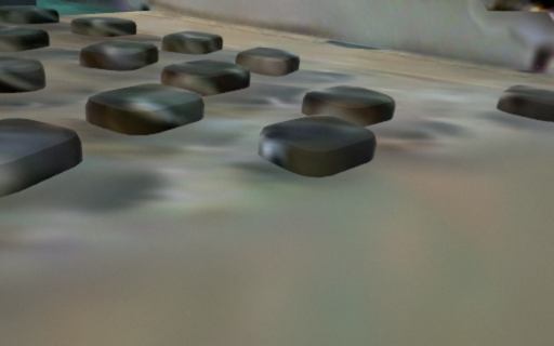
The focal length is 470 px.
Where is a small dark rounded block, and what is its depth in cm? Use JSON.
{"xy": [157, 110], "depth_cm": 13.3}
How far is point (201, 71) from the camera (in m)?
0.18
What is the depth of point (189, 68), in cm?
17.9
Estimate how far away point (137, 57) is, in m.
0.20
